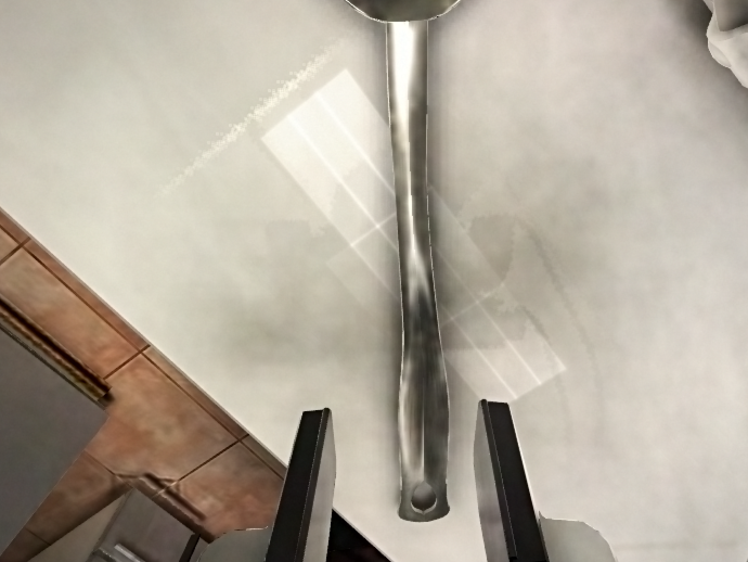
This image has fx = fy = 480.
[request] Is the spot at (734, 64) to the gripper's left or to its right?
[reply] right
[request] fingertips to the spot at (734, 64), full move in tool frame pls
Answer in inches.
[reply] 3 inches to the right, 3 inches up and 1 inch forward
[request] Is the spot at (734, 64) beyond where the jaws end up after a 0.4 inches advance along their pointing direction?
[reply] yes
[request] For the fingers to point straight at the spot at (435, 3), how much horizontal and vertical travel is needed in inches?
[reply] 0 inches to the right and 4 inches up
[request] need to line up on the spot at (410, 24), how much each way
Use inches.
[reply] 0 inches to the right and 3 inches up
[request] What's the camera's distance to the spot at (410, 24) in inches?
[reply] roughly 4 inches
